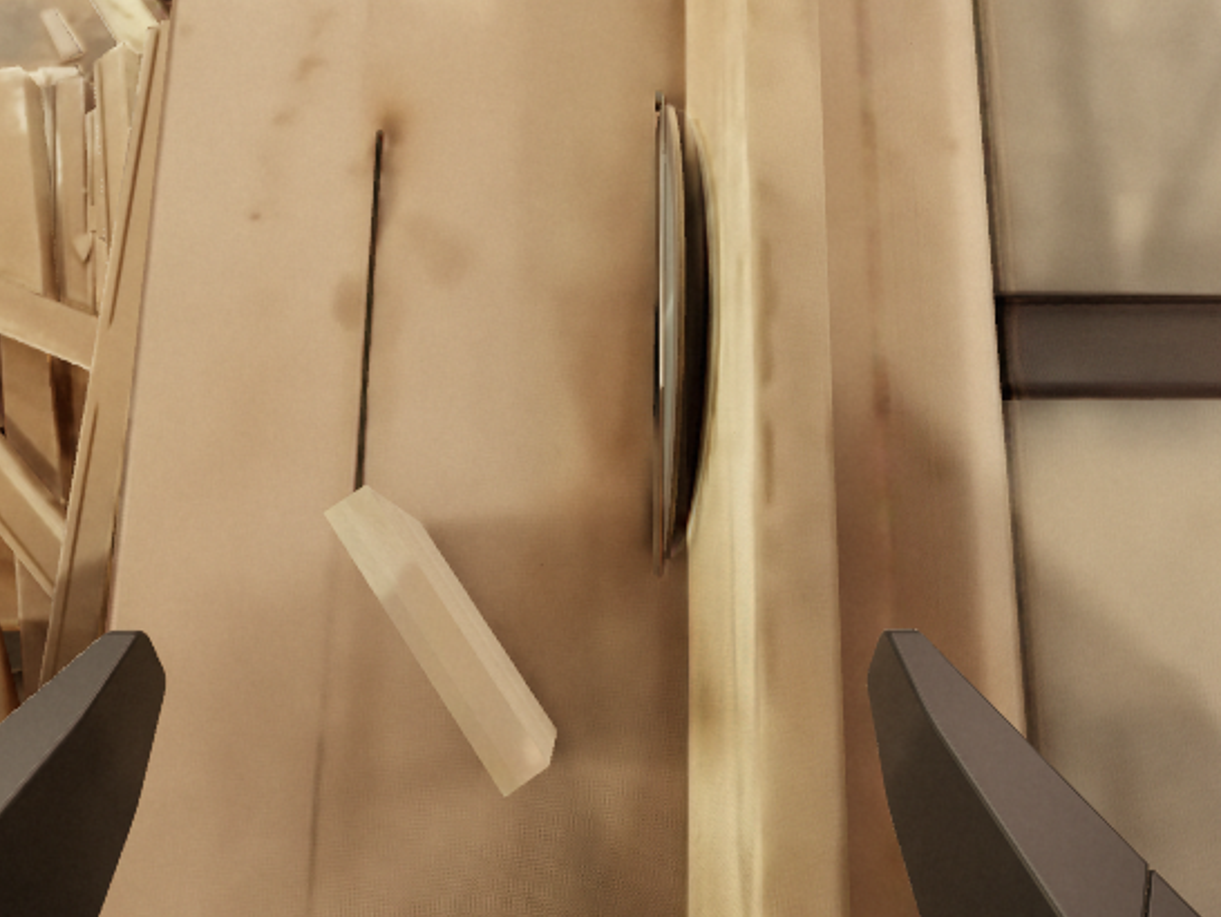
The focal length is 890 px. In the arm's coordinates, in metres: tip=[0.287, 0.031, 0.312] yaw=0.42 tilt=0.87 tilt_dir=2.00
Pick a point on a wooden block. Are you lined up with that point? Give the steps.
Wooden block: pixel (493, 710)
Going straight down, the gripper lands at: (561, 640)
Offset right in the image ≈ -0.019 m
Offset up in the image ≈ -0.020 m
Image right, in the arm's axes = (cos(yaw), sin(yaw)) = (cos(0.42), sin(0.42)) = (0.913, 0.408)
Image up, in the arm's axes = (-sin(yaw), cos(yaw)) = (-0.408, 0.913)
Move = offset right × image right + offset up × image up = -0.019 × (0.913, 0.408) + (-0.020) × (-0.408, 0.913) = (-0.009, -0.026) m
Target = tip + move = (0.287, 0.031) + (-0.009, -0.026) = (0.278, 0.005) m
Distance to move = √((-0.009)² + (-0.026)²) = 0.028 m
Lined up (within 0.02 m)? 0.028 ≥ 0.02, so no
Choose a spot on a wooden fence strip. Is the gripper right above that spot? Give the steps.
Wooden fence strip: pixel (754, 338)
Going straight down, the gripper lands at: (561, 640)
Offset right in the image ≈ 0.068 m
Offset up in the image ≈ 0.103 m
Image right, in the arm's axes = (cos(yaw), sin(yaw)) = (cos(0.42), sin(0.42)) = (0.913, 0.408)
Image up, in the arm's axes = (-sin(yaw), cos(yaw)) = (-0.408, 0.913)
Move = offset right × image right + offset up × image up = 0.068 × (0.913, 0.408) + 0.103 × (-0.408, 0.913) = (0.020, 0.122) m
Target = tip + move = (0.287, 0.031) + (0.020, 0.122) = (0.307, 0.153) m
Distance to move = √(0.020² + 0.122²) = 0.124 m
Lined up (within 0.02 m)? 0.124 ≥ 0.02, so no
